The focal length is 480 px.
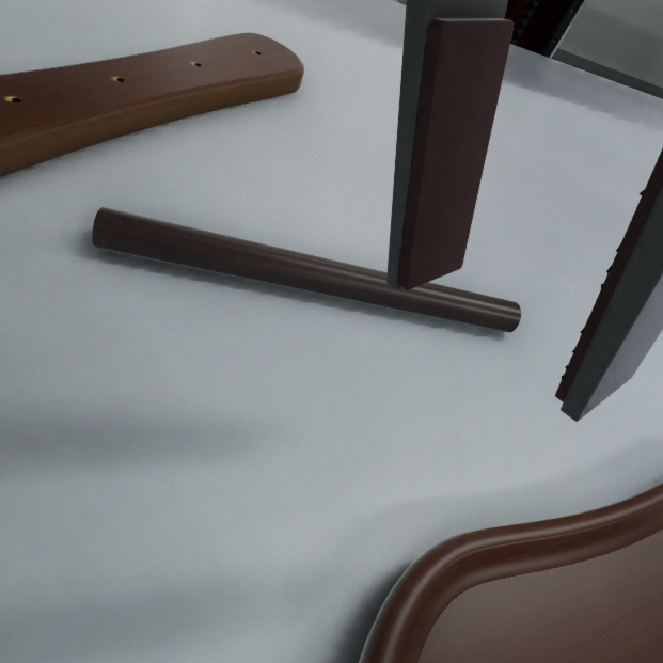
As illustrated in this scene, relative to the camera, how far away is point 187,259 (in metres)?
0.186

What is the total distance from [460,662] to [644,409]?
16.4 centimetres

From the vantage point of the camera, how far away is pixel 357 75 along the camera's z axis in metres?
0.349

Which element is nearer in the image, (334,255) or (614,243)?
(334,255)

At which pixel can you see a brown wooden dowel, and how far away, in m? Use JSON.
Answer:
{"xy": [366, 284], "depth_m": 0.199}

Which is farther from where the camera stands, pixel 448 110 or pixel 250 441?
pixel 250 441

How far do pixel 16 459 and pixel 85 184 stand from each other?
0.116 metres

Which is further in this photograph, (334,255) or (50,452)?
(334,255)

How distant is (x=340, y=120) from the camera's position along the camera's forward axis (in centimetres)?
30.1

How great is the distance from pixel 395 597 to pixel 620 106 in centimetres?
62.3

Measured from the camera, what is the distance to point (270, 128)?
27.1 centimetres

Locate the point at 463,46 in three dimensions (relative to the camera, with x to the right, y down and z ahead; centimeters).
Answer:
(2.4, -5.1, 8.2)

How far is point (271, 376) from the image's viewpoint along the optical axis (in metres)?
0.175

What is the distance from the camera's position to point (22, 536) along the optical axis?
0.420 ft

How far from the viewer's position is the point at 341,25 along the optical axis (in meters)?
0.398

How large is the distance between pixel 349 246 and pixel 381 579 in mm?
144

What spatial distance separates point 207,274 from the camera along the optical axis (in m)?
0.195

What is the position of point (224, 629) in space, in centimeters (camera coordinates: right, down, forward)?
(-2.5, 7.4, 12.7)
